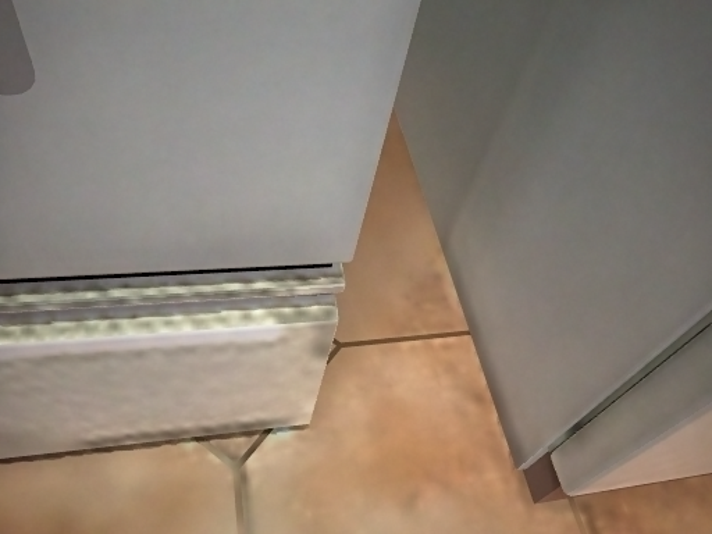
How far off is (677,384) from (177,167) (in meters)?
0.356

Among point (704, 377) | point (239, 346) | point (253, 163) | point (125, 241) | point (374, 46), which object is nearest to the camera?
point (374, 46)

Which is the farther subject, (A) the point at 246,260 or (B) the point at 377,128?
(A) the point at 246,260

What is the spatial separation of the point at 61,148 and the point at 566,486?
1.642ft

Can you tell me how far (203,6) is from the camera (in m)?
0.223

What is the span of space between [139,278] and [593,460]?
397 mm

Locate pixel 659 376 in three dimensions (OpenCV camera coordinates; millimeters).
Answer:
(218, 78, 421)

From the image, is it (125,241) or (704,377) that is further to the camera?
(704,377)

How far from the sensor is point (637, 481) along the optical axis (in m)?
0.549

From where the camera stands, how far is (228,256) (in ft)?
1.153

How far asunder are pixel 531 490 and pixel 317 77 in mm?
532

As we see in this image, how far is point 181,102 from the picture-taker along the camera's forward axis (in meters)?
0.257

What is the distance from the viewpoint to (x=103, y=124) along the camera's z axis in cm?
25.9

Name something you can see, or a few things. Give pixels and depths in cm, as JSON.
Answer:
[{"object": "stove bottom drawer", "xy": [198, 330], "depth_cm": 41.0}]

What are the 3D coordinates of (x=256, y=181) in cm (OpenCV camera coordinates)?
(-5.2, -4.4, 30.4)

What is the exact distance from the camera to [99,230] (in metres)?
0.313

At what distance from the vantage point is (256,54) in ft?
0.801

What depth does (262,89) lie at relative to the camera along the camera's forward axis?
0.259 metres
